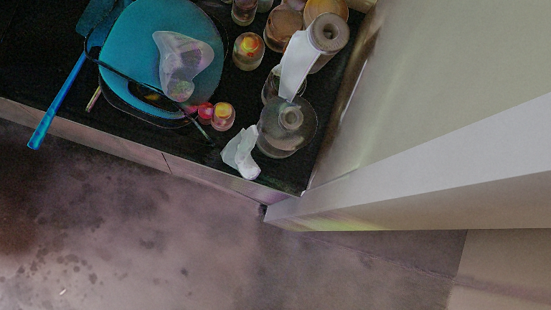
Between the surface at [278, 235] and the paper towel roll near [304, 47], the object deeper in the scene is the surface at [278, 235].
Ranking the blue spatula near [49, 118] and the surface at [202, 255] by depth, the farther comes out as the surface at [202, 255].
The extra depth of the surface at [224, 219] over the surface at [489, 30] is 1.6 metres.
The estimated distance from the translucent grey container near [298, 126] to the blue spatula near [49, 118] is 0.7 metres.
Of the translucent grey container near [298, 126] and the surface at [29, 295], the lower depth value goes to the translucent grey container near [298, 126].
